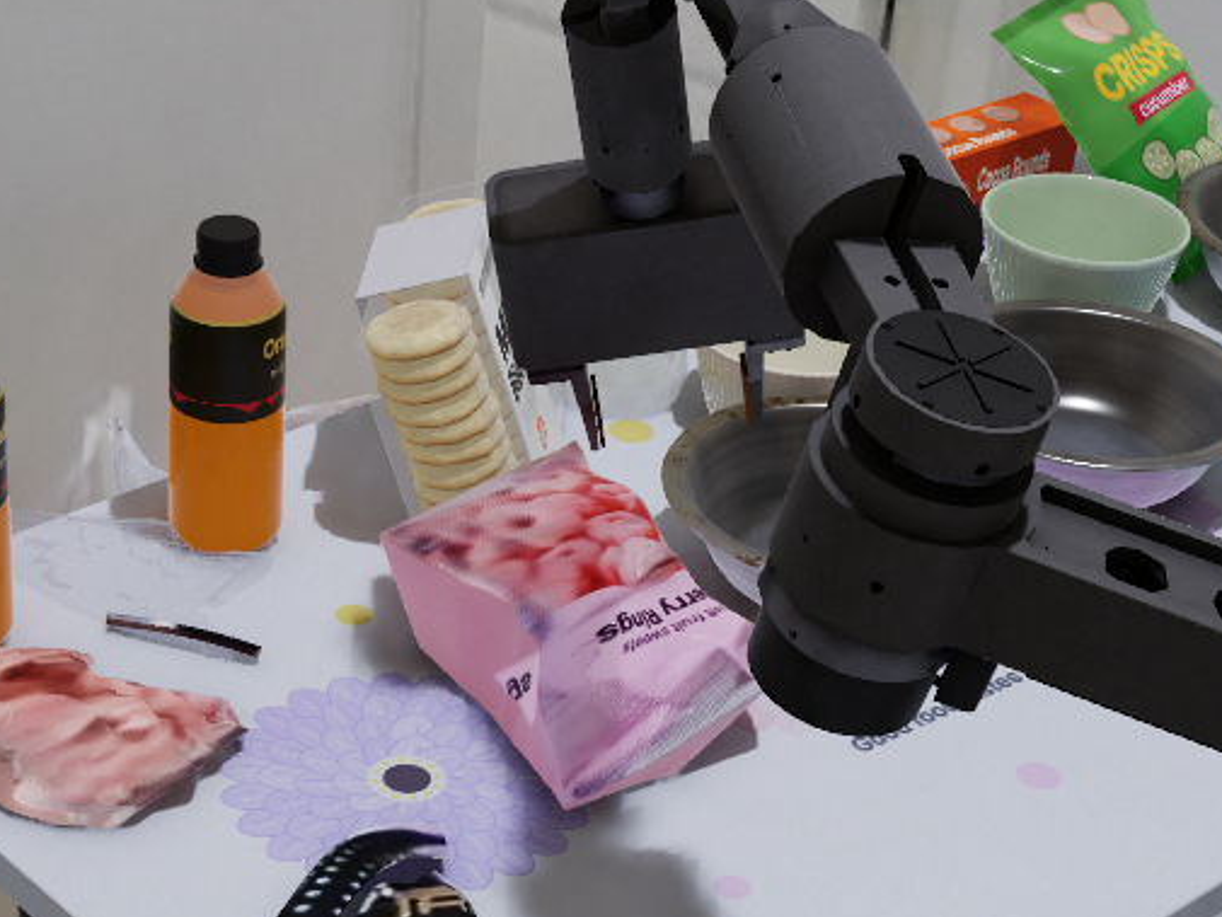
Query: Is the pink snack bag @ (521, 601)'s width bigger than 0.068 m? Reply YES or NO.
Result: YES
Query: Any idea how far the pink snack bag @ (521, 601) is from the green chips bag @ (1145, 102)?
Result: 0.66 m
Query: Can you tell me which is farther away, the pink snack bag @ (521, 601) or the green chips bag @ (1145, 102)?
Result: the green chips bag
Query: Need depth of the crumpled clear plastic wrapper @ (141, 579) from the camera.
Result: 1.40 m
